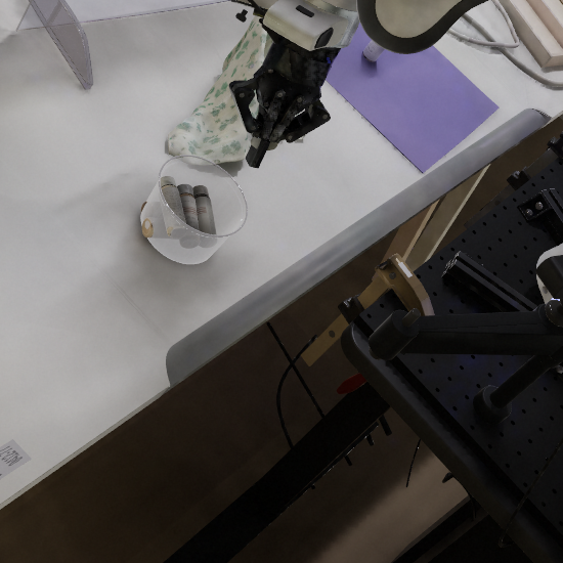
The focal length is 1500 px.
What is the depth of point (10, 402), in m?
1.51
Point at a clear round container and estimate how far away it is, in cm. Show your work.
Location: (193, 174)
Endpoints: (153, 245), (226, 172)
Apparent size = sqrt((226 - 153)^2 + (245 - 172)^2) = 103 px
Real size ≈ 12.6 cm
Depth = focal length * real size / apparent size = 1500 * 12.6 / 103 = 183.5 cm
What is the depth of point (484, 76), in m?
2.32
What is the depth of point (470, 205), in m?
3.33
